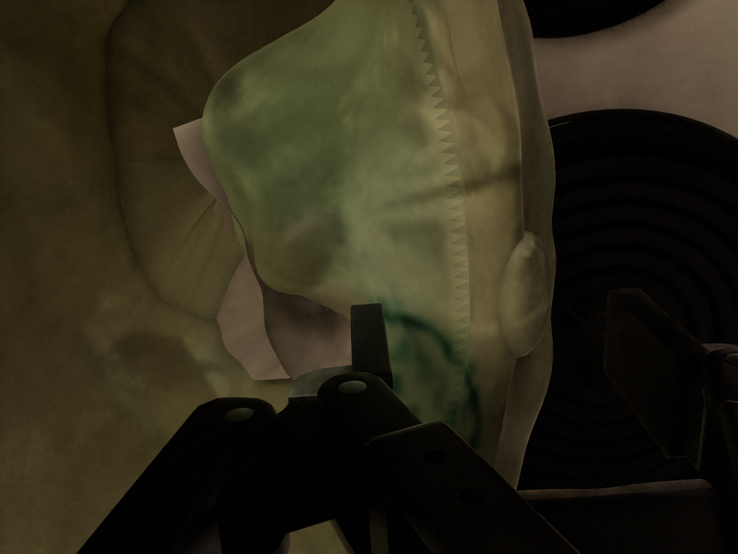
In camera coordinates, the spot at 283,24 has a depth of 0.33 metres.
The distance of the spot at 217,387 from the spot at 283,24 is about 0.17 metres.
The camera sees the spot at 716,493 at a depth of 0.09 metres.
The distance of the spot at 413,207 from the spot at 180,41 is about 0.21 metres.
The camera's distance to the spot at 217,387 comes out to 0.34 metres.
